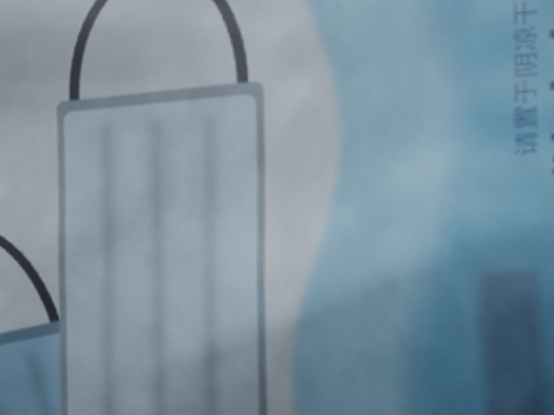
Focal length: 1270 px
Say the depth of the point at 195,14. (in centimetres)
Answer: The depth of the point at 195,14 is 15.2 cm.
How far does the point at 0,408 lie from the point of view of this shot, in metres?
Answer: The distance between the lens and the point at 0,408 is 0.161 m.
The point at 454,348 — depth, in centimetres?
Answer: From the lens, the point at 454,348 is about 16.0 cm away.
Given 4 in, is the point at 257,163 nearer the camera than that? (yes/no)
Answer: No
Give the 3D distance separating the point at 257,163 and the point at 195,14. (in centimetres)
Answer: Measured in 3D, the distance from the point at 257,163 to the point at 195,14 is 1.9 cm.
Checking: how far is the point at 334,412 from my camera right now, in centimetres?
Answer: The distance between the lens and the point at 334,412 is 16.1 cm.
